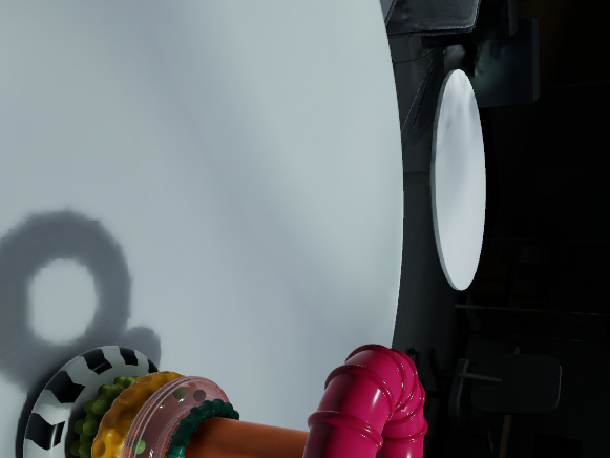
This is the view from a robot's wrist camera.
How far are the translucent pink ring near (145, 450) and the dark green ring near (193, 419) from each other in centimeters? Round it. approx 3 centimetres
Would the translucent pink ring near (145, 450) be farther from the viewpoint than the point at (92, 395)? Reply YES or NO. NO
the depth at the dark green ring near (193, 419) in centimeters? Round it. Its depth is about 31 centimetres.
Please compare the point at (248, 188) and the point at (223, 431) and say which is nearer to the camera. The point at (223, 431) is closest.
From this vantage point, how far off is the point at (93, 32) in centimeters? Round it. I'd say 38 centimetres.
What's the camera's distance to the point at (50, 191) in centimeters? Round it. Roughly 35 centimetres.
Checking: how far is the point at (114, 187) from my camera right now in centimeters? Round it. The depth is 40 centimetres.
Estimate the distance between the camera and the point at (296, 80). (in centimeters) Round it. Somewhere near 61 centimetres.
